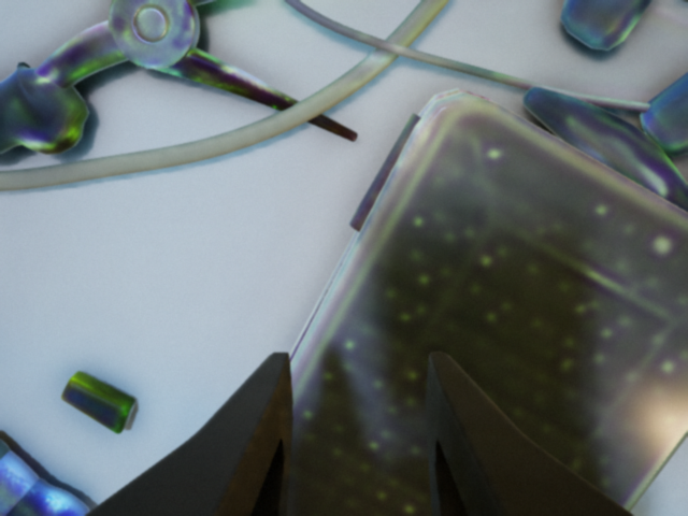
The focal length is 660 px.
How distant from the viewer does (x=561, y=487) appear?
0.067 m

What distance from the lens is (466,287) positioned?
0.493 ft

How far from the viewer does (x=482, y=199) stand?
14.4 centimetres

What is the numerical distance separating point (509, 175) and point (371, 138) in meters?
0.043

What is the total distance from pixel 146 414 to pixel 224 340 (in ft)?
0.111

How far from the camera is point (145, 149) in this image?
17.4cm

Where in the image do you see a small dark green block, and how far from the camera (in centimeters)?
(99, 398), 18.5 centimeters

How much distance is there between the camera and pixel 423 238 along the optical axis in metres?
0.148

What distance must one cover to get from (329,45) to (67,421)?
0.132 meters

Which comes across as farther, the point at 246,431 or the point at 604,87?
the point at 604,87

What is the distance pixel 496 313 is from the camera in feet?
0.496

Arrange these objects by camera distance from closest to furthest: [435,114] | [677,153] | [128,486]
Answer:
[128,486]
[435,114]
[677,153]

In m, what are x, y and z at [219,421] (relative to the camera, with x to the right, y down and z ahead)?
(-0.016, 0.021, 0.083)

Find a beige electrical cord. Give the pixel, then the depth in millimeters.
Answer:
(16, 182), 172 millimeters

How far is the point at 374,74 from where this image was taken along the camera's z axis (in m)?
0.162

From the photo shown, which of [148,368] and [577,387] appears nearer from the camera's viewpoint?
[577,387]

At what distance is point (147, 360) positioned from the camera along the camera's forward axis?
0.190 metres

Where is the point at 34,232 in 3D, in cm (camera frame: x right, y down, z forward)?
(-8.5, -0.7, 18.1)

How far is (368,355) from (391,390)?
11mm
